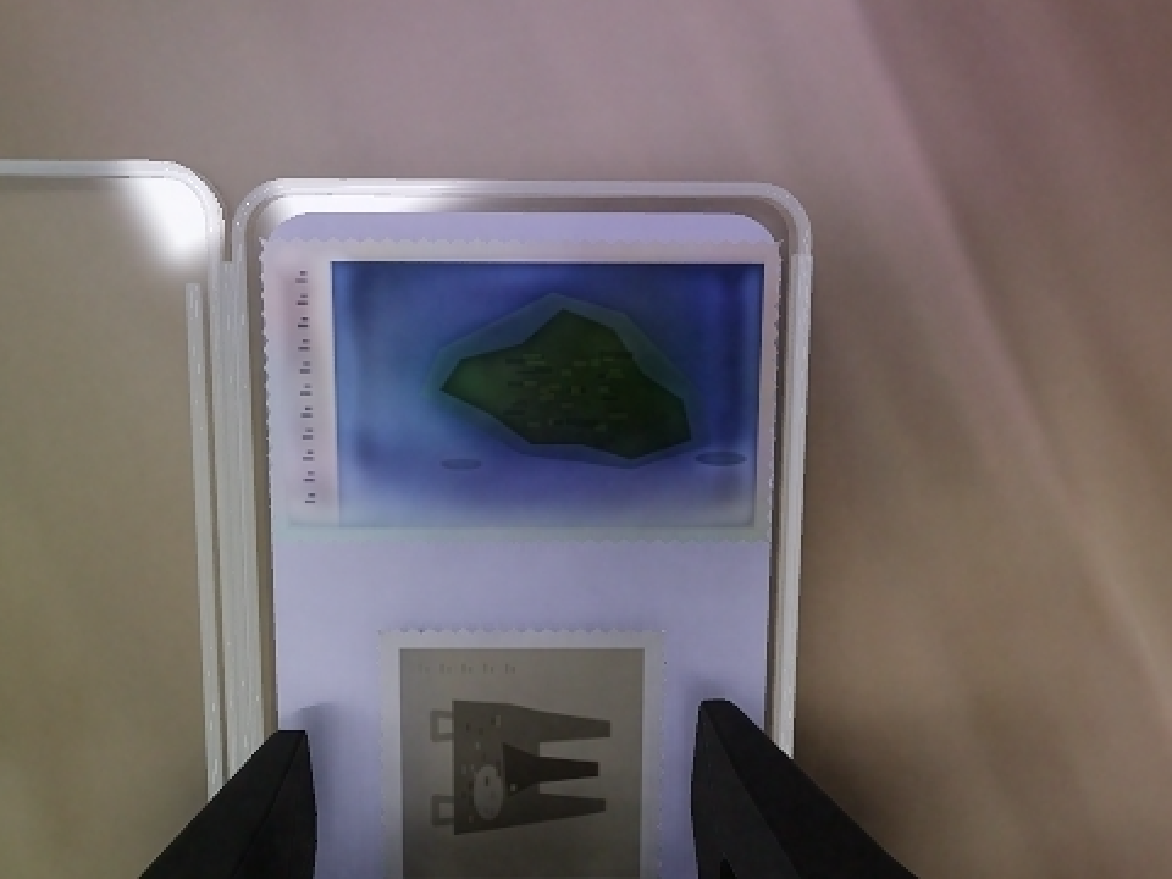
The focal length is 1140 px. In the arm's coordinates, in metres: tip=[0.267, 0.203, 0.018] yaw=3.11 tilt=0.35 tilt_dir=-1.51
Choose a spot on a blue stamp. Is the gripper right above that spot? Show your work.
Blue stamp: at (416, 401)
Where the gripper would land: (504, 739)
Gap right in the image: about -0.008 m
Gap up in the image: about 0.035 m
Image right, in the arm's axes = (cos(yaw), sin(yaw)) = (cos(3.11), sin(3.11)) = (-1.000, 0.032)
Image up, in the arm's axes = (-sin(yaw), cos(yaw)) = (-0.032, -1.000)
Move = gap right * image right + gap up * image up = -0.008 * (-1.000, 0.032) + 0.035 * (-0.032, -1.000) = (0.007, -0.035) m
Goal = tip + move = (0.267, 0.203) + (0.007, -0.035) = (0.274, 0.168) m
Length of the move = sqrt(0.007^2 + (-0.035)^2) = 0.036 m
Lined up (within 0.02 m)? 0.036 >= 0.02, so no
